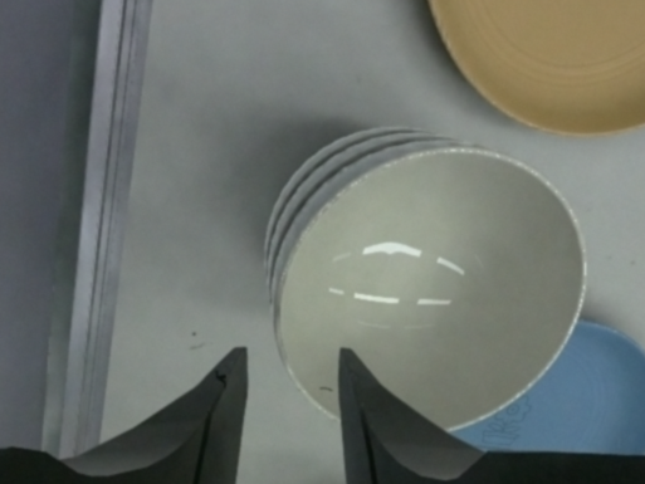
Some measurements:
**Which is closer: the spot at (x=568, y=273), the white bowl at (x=396, y=260)? Answer in a sentence.**
Between the spot at (x=568, y=273) and the white bowl at (x=396, y=260), the one that comes first in depth is the spot at (x=568, y=273).

**How far is the spot at (x=112, y=352) from me, looking through this camera? Answer in a sentence.**
The distance from the camera to the spot at (x=112, y=352) comes out to 28.1 cm.

**Which of the two, the spot at (x=522, y=137) or the spot at (x=148, y=475), is further from the camera? Answer in a sentence.**
Of the two, the spot at (x=522, y=137) and the spot at (x=148, y=475), the farther is the spot at (x=522, y=137).

